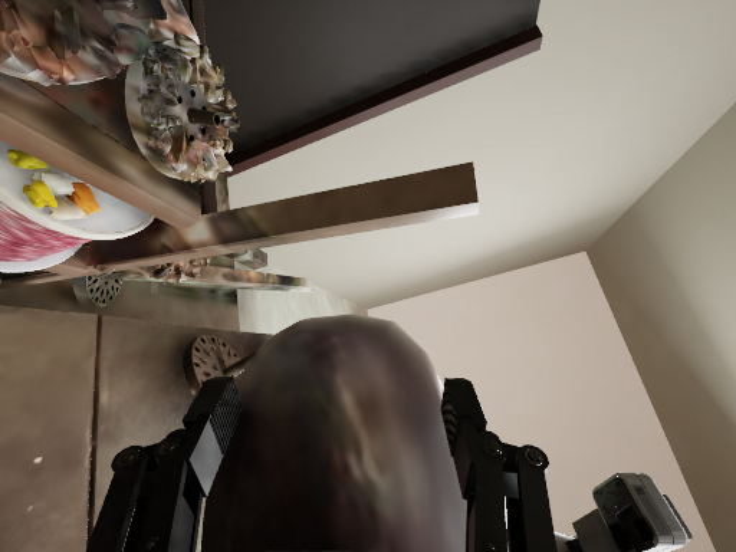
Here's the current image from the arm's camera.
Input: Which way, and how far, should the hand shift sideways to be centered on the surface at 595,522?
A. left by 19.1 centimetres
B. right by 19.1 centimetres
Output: B. right by 19.1 centimetres
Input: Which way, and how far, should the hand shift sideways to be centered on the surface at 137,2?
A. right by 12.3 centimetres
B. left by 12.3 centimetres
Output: B. left by 12.3 centimetres
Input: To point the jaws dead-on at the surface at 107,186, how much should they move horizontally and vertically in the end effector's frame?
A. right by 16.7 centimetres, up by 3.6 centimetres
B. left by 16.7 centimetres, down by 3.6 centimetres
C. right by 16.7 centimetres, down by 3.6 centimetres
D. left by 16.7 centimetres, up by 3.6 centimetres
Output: D. left by 16.7 centimetres, up by 3.6 centimetres
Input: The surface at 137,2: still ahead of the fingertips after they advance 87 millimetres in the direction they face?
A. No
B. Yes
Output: B. Yes
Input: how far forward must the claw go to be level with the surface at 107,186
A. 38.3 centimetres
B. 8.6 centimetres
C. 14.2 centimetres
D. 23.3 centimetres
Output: C. 14.2 centimetres
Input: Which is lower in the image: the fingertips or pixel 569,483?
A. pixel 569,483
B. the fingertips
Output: A. pixel 569,483
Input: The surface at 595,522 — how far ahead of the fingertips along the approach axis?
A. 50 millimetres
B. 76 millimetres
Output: A. 50 millimetres
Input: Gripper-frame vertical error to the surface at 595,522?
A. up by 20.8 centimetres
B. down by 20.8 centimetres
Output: B. down by 20.8 centimetres
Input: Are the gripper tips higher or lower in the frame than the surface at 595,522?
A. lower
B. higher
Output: B. higher
